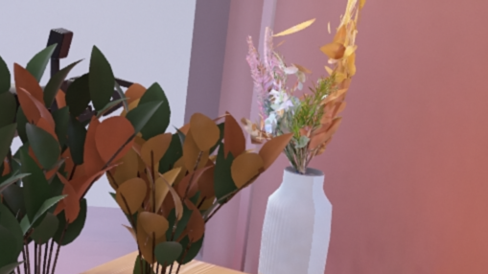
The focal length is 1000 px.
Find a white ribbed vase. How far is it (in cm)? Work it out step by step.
Position in the image: (290, 244)
Endpoints: (260, 249), (326, 256)
Size in pixels = √((326 - 260)² + (256 - 249)²) = 66 px
True size ≈ 9.5 cm
Depth = focal length · true size / size in pixels = 1000 · 9.5 / 66 = 143.9 cm
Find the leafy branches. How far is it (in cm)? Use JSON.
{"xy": [49, 142], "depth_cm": 75.5}
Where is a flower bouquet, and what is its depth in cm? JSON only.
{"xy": [345, 53], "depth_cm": 135.1}
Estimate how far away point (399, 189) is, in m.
1.938
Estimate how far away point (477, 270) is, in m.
1.609
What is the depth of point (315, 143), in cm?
139.5
